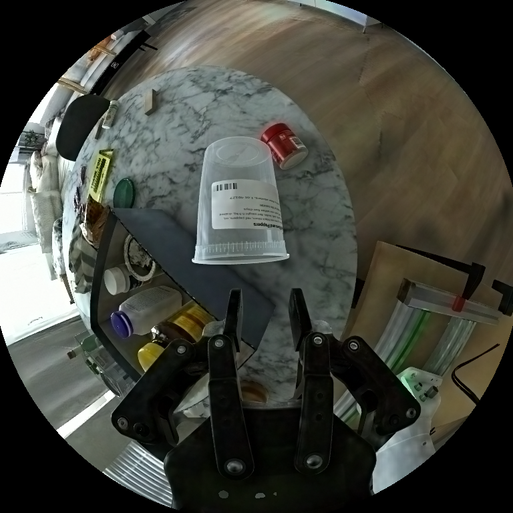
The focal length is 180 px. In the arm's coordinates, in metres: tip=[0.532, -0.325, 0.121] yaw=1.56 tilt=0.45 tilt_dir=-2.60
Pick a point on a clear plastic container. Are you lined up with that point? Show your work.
Clear plastic container: at (230, 214)
Going straight down, the gripper lands at: (285, 259)
Offset right in the image ≈ -0.043 m
Offset up in the image ≈ 0.060 m
Image right, in the arm's axes = (cos(yaw), sin(yaw)) = (cos(1.56), sin(1.56)) = (0.011, 1.000)
Image up, in the arm's axes = (-sin(yaw), cos(yaw)) = (-1.000, 0.011)
Move = offset right × image right + offset up × image up = -0.043 × (0.011, 1.000) + 0.060 × (-1.000, 0.011) = (-0.060, -0.042) m
New position = tip + move = (0.532, -0.325) + (-0.060, -0.042) = (0.472, -0.367) m
Distance to move = √((-0.060)² + (-0.042)²) = 0.073 m
Lined up (within 0.02 m)? 0.073 ≥ 0.02, so no
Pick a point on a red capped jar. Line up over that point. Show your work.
Red capped jar: at (282, 151)
Going straight down, the gripper lands at: (285, 259)
Offset right in the image ≈ -0.001 m
Offset up in the image ≈ 0.143 m
Image right, in the arm's axes = (cos(yaw), sin(yaw)) = (cos(1.56), sin(1.56)) = (0.011, 1.000)
Image up, in the arm's axes = (-sin(yaw), cos(yaw)) = (-1.000, 0.011)
Move = offset right × image right + offset up × image up = -0.001 × (0.011, 1.000) + 0.143 × (-1.000, 0.011) = (-0.143, 0.001) m
New position = tip + move = (0.532, -0.325) + (-0.143, 0.001) = (0.389, -0.324) m
Distance to move = √((-0.143)² + 0.001²) = 0.143 m
Already lined up (within 0.02 m)? 0.143 ≥ 0.02, so no
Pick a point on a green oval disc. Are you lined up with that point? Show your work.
Green oval disc: at (124, 193)
Going straight down, the gripper lands at: (285, 259)
Offset right in the image ≈ -0.344 m
Offset up in the image ≈ 0.132 m
Image right, in the arm's axes = (cos(yaw), sin(yaw)) = (cos(1.56), sin(1.56)) = (0.011, 1.000)
Image up, in the arm's axes = (-sin(yaw), cos(yaw)) = (-1.000, 0.011)
Move = offset right × image right + offset up × image up = -0.344 × (0.011, 1.000) + 0.132 × (-1.000, 0.011) = (-0.136, -0.343) m
New position = tip + move = (0.532, -0.325) + (-0.136, -0.343) = (0.396, -0.668) m
Distance to move = √((-0.136)² + (-0.343)²) = 0.369 m
Lined up (within 0.02 m)? 0.369 ≥ 0.02, so no
